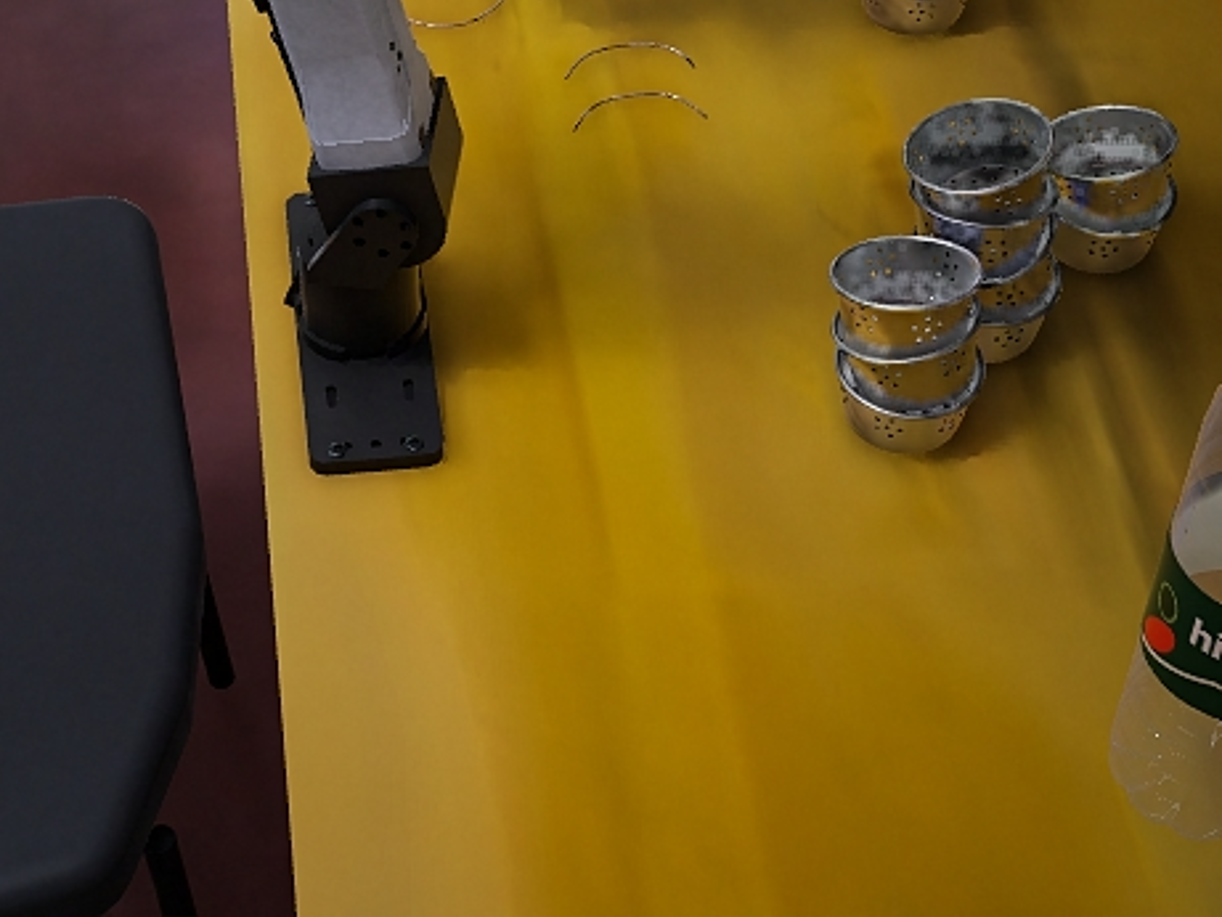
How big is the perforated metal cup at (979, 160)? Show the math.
Actual size: about 7.1 cm
Endpoints: (901, 160), (1046, 160)
Apparent size = 1046 - 901 = 145 px
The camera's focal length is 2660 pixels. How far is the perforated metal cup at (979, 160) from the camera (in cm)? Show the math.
Distance from the camera = focal length * actual size / apparent size = 2660 * 7.1 / 145 = 130.2 cm
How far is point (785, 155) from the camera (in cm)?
150.4
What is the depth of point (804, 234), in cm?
146.1
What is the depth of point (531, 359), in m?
1.404
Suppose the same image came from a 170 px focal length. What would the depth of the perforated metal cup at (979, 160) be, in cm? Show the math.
Distance from the camera = focal length * actual size / apparent size = 170 * 7.1 / 145 = 8.3 cm
